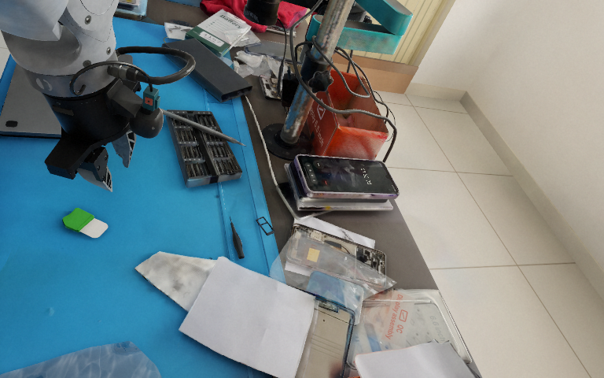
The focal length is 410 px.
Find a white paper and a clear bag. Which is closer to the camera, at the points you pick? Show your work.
White paper: at (243, 319), depth ≈ 46.1 cm
Clear bag: at (326, 269), depth ≈ 54.1 cm
Depths: 46.1 < 54.1
Answer: white paper
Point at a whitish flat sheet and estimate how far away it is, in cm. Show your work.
Position in the image: (182, 289)
Opposite edges: (158, 252), (202, 286)
Size in the image = sqrt((202 - 158)^2 + (286 - 252)^2) = 56 px
Actual size ≈ 6.9 cm
Depth = focal length * actual size / size in the image = 410 * 6.9 / 56 = 50.5 cm
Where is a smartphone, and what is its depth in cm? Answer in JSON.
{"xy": [352, 179], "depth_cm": 64.5}
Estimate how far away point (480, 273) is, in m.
1.798
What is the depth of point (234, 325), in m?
0.453
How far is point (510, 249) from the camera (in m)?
1.981
